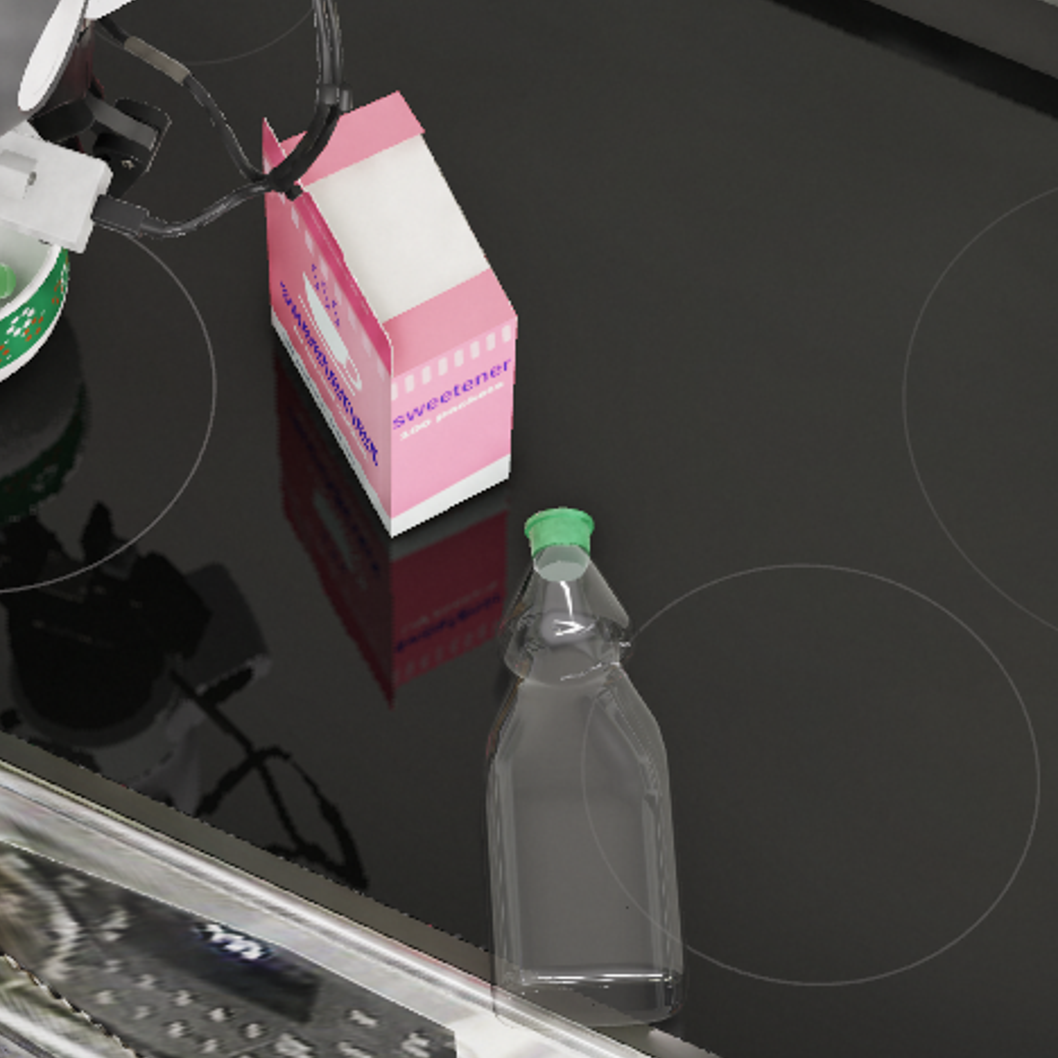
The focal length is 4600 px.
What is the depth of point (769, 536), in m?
2.065
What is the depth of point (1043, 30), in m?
2.218
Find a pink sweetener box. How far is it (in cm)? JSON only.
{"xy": [437, 317], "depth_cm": 193.5}
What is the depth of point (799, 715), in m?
2.022
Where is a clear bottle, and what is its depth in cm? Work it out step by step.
Location: (561, 857)
Endpoints: (565, 545), (592, 1028)
Size in the image = √((592 − 565)² + (1028 − 545)²) = 484 px
True size ≈ 21.3 cm
Depth = focal length × true size ÷ size in the image = 4600 × 21.3 ÷ 484 = 202.4 cm
